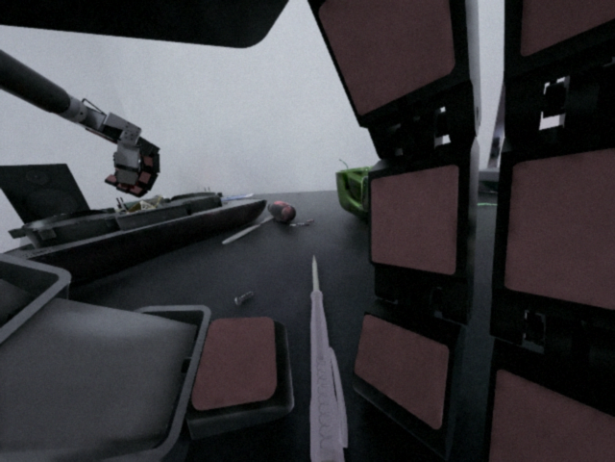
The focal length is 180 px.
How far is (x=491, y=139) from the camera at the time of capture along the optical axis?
403mm

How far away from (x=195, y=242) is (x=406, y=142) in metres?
0.294

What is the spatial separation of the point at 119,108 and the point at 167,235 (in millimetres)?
1682

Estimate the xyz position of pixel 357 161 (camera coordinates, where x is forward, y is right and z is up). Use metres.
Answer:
(0.566, 0.156, 0.216)

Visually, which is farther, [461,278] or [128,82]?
[128,82]

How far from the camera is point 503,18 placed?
344mm

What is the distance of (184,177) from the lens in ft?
3.724

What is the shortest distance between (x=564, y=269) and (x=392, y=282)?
0.040 metres

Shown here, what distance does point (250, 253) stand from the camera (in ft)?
0.676

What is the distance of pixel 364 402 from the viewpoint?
66mm

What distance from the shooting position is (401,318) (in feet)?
0.197

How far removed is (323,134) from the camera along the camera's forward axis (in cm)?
59.3

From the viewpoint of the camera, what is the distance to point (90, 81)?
1115 millimetres

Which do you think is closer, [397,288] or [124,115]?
[397,288]

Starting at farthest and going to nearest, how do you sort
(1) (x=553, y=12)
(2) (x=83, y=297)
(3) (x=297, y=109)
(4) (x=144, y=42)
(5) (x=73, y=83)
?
(5) (x=73, y=83), (4) (x=144, y=42), (3) (x=297, y=109), (2) (x=83, y=297), (1) (x=553, y=12)

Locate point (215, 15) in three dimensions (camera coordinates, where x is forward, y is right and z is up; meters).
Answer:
(0.031, -0.016, 0.036)

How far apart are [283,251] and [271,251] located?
0.015 meters
